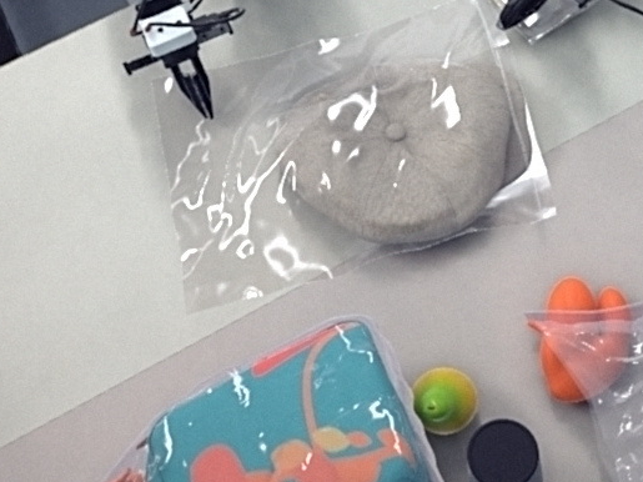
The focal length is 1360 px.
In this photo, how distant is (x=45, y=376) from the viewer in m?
1.419

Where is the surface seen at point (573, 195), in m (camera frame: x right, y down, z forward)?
(0.263, -0.047, 1.403)

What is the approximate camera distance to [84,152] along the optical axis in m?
1.507

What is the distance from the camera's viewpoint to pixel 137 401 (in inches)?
54.89

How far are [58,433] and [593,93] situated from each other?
656mm

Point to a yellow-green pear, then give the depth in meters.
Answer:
[433, 405], 1.257 meters

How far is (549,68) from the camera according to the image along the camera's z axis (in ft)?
4.793

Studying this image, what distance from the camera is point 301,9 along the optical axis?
5.031 ft

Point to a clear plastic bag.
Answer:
(270, 200)

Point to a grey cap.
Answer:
(425,217)

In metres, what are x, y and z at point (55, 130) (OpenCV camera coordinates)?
(-0.291, -0.122, 1.522)

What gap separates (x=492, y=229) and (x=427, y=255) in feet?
0.239

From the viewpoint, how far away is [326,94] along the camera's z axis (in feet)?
4.699

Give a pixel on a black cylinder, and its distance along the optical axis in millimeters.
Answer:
(511, 458), 1192 millimeters

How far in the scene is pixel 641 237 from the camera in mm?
1376

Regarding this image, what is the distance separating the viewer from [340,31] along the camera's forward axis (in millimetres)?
1516
